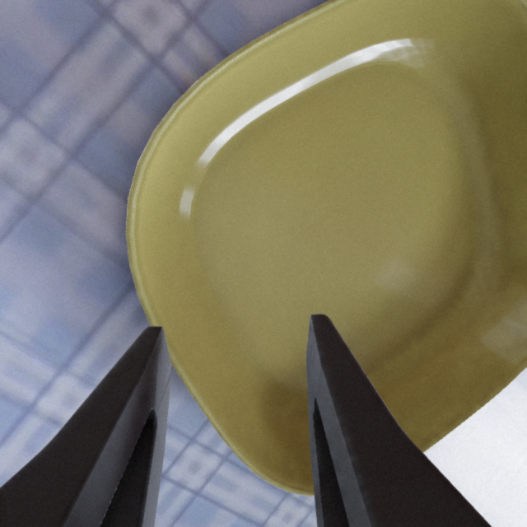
Identify whether the surface at (308, 37) is left or right of the gripper in the image. Answer: Right.
Am I, at my fingertips, closer than 10 inches to the surface at (520, 137)? True or false? Answer: True.
How far would my fingertips travel in a straight line to get to the surface at (318, 195) in inches? Answer: 3.0 inches.
How far ahead of the fingertips, in the direction they point, is the surface at (308, 37) in inches? Answer: 2.8 inches.
